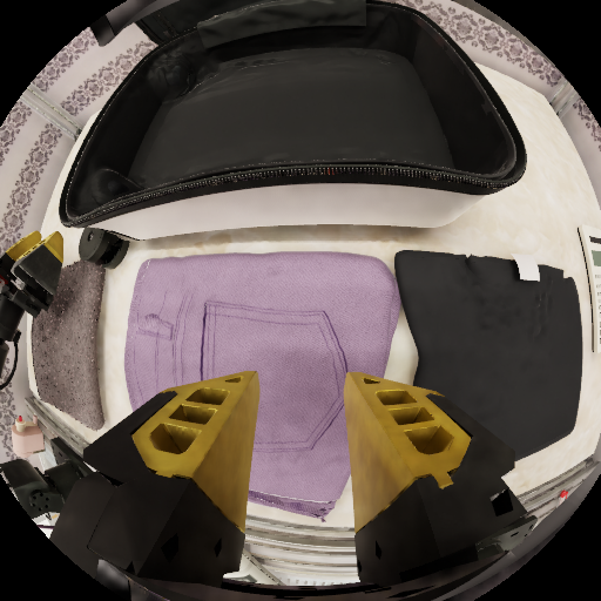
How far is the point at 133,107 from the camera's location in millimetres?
176

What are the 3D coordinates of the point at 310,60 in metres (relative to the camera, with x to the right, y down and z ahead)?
(0.014, -0.326, 0.207)

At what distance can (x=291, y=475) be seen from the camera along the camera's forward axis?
0.558ft

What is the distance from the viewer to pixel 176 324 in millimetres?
198

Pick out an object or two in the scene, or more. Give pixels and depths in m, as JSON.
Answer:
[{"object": "black folded clothing", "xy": [466, 305], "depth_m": 0.157}, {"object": "open suitcase", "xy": [397, 107], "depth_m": 0.180}, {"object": "dark grey folded cloth", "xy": [66, 335], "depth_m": 0.199}]

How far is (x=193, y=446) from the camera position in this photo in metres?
0.039

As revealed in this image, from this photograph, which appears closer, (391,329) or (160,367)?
(391,329)

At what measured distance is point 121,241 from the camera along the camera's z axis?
22.5cm

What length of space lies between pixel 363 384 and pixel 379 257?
137 millimetres

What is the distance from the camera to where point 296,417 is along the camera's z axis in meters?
0.176

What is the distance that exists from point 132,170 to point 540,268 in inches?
18.14

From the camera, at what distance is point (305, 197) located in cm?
12.6

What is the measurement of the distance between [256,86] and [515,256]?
1.110 feet

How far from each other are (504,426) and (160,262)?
36.5cm

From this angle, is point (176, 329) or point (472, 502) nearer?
point (472, 502)

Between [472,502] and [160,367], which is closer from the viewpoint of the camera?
[472,502]

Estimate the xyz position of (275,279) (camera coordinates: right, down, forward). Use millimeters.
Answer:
(-20, -16, 189)

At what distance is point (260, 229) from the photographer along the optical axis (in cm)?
20.5
